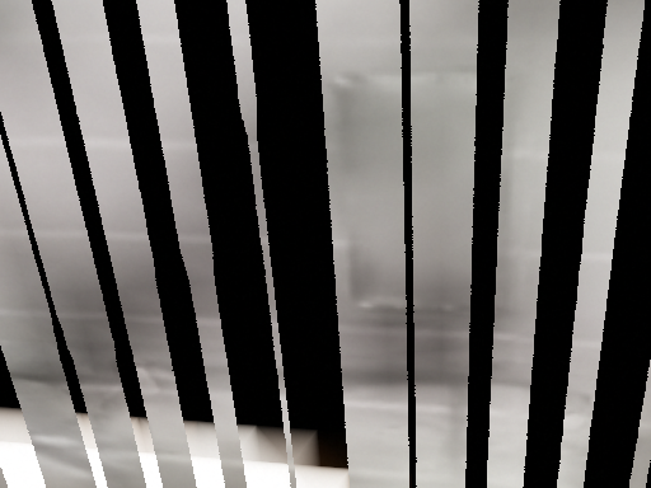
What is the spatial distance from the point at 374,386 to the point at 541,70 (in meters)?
0.181

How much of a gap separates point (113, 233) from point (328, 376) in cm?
12.4

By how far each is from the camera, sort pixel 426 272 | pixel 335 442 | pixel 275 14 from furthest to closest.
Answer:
pixel 335 442 → pixel 426 272 → pixel 275 14

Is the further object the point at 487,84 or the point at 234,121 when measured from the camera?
the point at 234,121

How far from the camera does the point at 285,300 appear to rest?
1.483ft

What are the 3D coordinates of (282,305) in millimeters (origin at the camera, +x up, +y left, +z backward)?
(-29, 20, -454)

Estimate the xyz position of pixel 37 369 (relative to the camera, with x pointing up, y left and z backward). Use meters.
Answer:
(-0.065, 0.149, -0.505)

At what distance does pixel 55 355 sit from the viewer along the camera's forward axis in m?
0.497

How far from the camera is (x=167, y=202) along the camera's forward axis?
1.415 ft

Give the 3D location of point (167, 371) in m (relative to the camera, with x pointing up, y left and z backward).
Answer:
(-0.064, 0.080, -0.491)

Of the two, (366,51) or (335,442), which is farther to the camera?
(335,442)

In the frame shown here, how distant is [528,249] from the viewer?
0.415 m

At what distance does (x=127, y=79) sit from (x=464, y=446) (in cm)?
24.3

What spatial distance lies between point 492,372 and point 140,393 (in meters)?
0.180

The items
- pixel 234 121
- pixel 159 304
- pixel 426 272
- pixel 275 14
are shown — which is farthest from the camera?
pixel 159 304

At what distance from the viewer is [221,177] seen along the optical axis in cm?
41.9

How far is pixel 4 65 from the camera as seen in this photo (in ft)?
1.328

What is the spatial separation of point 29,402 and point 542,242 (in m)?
0.285

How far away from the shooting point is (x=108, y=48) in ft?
1.288

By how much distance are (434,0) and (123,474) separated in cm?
32.2

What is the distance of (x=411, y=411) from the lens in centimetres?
47.9

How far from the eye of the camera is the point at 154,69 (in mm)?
395
